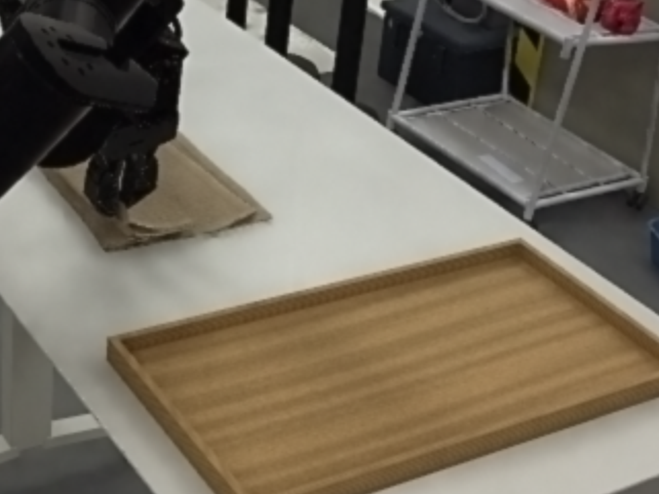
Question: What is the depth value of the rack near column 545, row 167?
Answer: About 3.24 m.

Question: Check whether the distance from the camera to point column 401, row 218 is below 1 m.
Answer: No.

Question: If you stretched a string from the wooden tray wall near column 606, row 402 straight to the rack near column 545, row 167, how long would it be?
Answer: About 1.97 m.

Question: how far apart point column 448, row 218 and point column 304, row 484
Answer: About 0.55 m.

